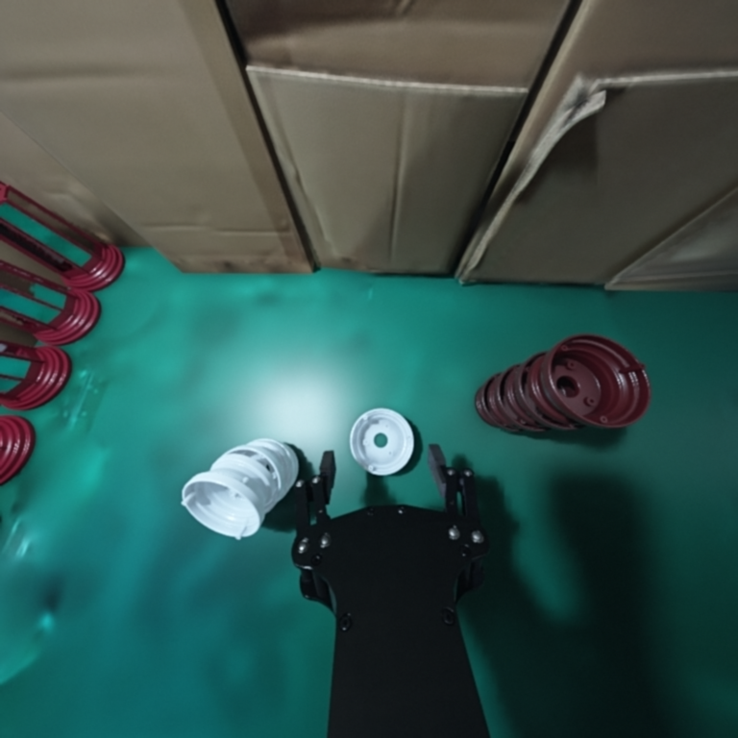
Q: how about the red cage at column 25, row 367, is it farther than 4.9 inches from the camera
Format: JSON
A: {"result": true}
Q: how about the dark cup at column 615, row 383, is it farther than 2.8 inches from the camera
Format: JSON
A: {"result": true}
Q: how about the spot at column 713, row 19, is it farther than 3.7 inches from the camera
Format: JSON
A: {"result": true}
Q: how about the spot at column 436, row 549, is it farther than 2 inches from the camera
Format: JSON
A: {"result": true}
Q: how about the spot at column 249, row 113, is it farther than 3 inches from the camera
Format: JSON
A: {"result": true}
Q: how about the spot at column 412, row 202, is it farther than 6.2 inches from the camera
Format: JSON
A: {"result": true}
